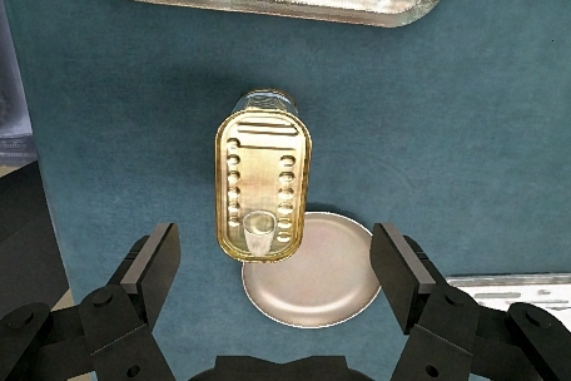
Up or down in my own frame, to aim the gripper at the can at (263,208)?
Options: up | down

down

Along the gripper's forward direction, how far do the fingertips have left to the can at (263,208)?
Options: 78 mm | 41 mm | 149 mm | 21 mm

41 mm

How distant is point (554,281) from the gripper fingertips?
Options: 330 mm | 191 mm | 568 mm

330 mm

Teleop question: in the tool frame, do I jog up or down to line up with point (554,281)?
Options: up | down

down

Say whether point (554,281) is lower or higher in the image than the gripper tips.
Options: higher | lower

lower

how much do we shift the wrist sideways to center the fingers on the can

6 mm left

